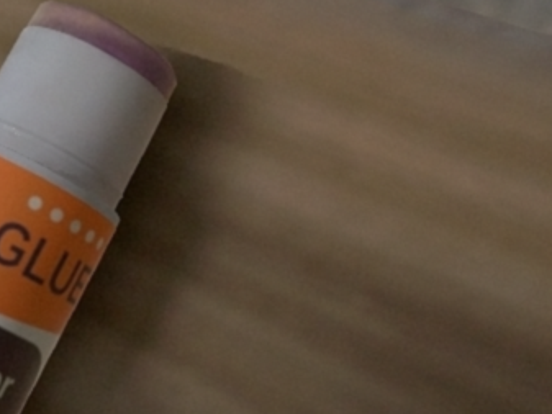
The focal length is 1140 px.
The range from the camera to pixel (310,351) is 16.3cm.
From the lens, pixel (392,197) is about 16.7cm away.
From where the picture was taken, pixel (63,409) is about 16.8cm away.
